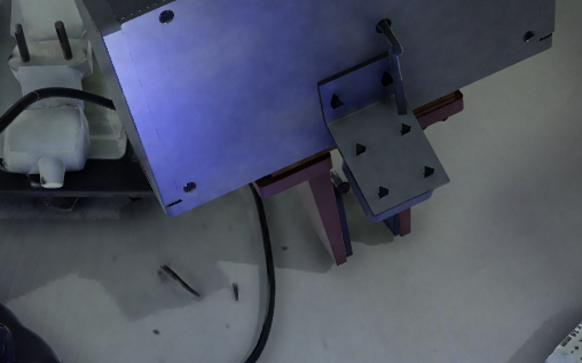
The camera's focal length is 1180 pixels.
the point at <390, 166> observed depth = 14.9 in
distance camera to the point at <112, 50> = 13.0 in
the point at <164, 113> distance from lens = 13.9 in
the point at <301, 20> camera depth = 13.9 in
